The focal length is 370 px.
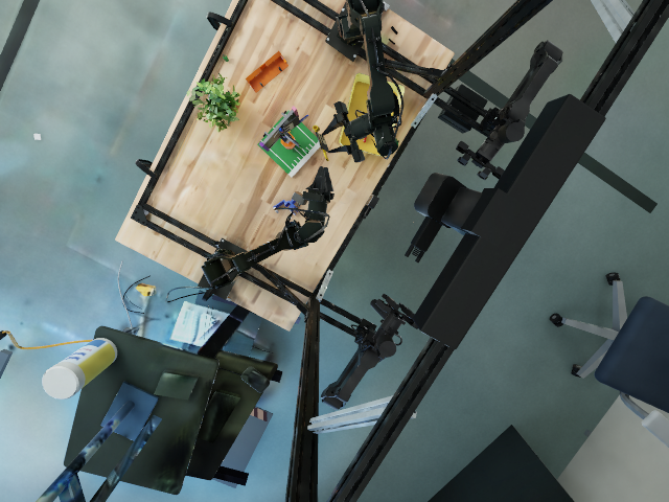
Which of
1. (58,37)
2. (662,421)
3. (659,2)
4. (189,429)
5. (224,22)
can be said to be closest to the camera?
(659,2)

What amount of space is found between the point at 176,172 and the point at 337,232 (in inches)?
25.15

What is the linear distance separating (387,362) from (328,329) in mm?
436

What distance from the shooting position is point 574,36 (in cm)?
209.2

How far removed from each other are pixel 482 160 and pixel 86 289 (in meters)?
2.28

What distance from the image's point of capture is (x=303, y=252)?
4.741 feet

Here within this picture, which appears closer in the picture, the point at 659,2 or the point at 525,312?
the point at 659,2

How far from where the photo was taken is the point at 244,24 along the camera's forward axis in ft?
4.27

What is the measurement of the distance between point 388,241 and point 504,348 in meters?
1.04

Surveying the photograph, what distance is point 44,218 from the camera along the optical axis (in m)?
2.16

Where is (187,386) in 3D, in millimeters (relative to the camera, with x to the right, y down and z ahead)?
(-535, 493, 1354)

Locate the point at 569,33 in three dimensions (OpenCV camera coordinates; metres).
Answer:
(1.318, -1.218, 2.089)

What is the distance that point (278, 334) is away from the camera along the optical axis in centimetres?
232.4

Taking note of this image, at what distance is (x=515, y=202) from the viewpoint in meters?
0.34

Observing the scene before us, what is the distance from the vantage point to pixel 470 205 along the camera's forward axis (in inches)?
14.44

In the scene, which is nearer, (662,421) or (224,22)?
(224,22)

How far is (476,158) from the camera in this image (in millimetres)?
1227
